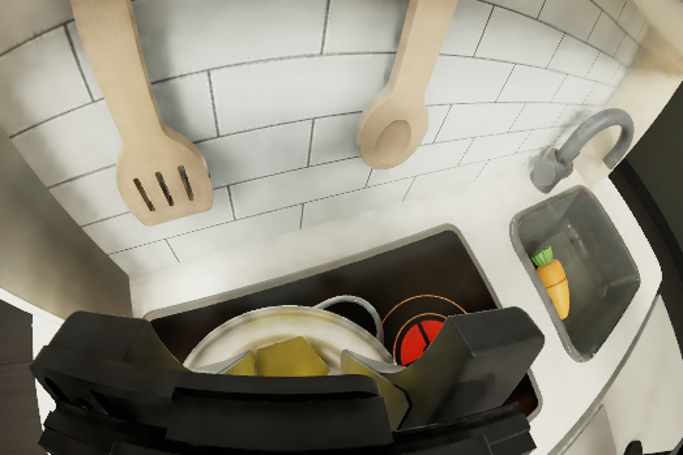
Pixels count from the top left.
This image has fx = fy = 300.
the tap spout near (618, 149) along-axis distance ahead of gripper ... 13.3 centimetres.
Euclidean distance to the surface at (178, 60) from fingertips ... 15.1 centimetres.
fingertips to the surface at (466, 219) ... 20.8 centimetres.
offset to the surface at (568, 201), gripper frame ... Right: 37.5 centimetres, then up: 2.2 centimetres, then forward: 17.5 centimetres.
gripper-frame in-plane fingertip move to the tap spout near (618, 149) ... Right: 41.1 centimetres, then up: 11.4 centimetres.
